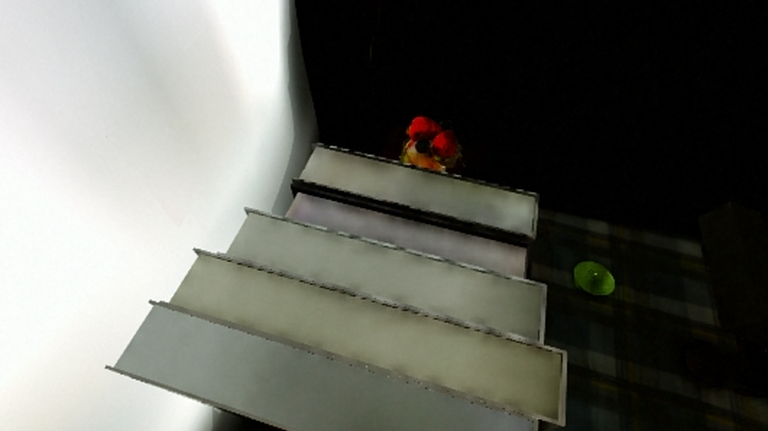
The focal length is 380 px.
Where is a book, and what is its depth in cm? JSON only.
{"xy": [524, 297], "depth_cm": 18.2}
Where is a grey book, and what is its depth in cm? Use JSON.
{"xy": [506, 204], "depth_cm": 24.0}
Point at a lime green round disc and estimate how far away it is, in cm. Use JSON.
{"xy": [600, 287], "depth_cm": 43.7}
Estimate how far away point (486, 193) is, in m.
0.245
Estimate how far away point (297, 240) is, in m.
0.197
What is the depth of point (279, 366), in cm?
16.2
